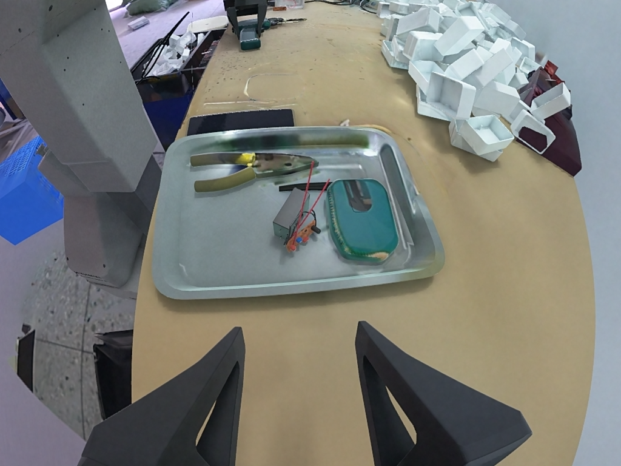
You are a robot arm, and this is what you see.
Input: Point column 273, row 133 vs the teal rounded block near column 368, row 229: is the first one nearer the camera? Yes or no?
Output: no
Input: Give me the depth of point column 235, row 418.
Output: 82 millimeters
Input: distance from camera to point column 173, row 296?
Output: 222 millimeters
